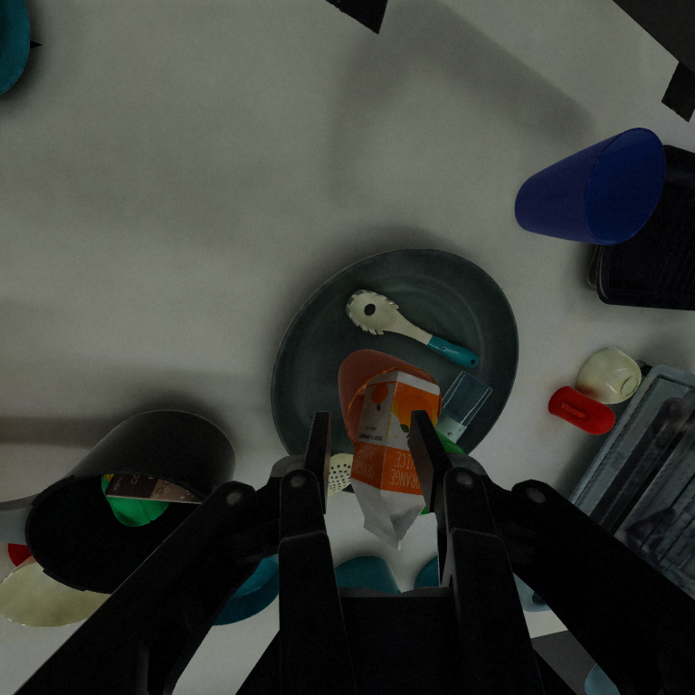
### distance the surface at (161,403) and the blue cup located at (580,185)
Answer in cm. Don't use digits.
Thirty-seven centimetres

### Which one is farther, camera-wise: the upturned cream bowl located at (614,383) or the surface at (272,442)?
The upturned cream bowl located at (614,383)

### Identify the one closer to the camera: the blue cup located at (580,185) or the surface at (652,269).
The blue cup located at (580,185)

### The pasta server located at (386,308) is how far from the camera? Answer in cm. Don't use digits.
Twenty-seven centimetres

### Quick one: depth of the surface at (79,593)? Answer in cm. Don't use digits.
Twenty-seven centimetres

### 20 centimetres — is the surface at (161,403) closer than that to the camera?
No

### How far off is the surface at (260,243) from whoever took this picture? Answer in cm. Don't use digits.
Twenty-three centimetres

